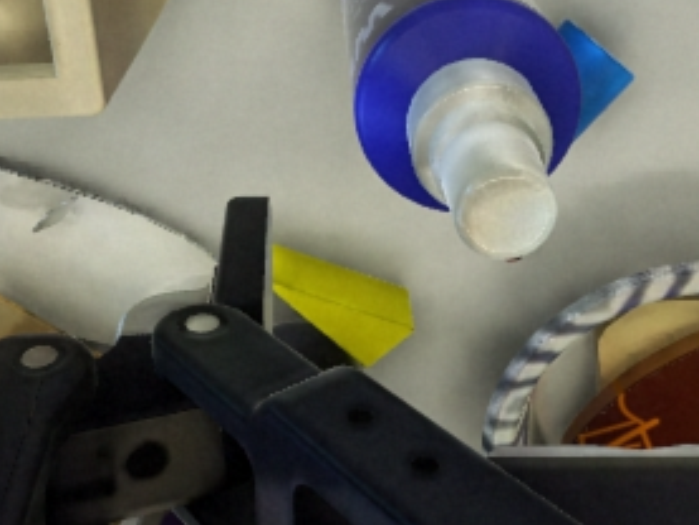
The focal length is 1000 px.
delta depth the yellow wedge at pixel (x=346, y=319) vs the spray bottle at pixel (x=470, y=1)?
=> 160 mm
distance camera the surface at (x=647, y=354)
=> 402 mm
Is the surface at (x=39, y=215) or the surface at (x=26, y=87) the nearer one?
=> The surface at (x=26, y=87)
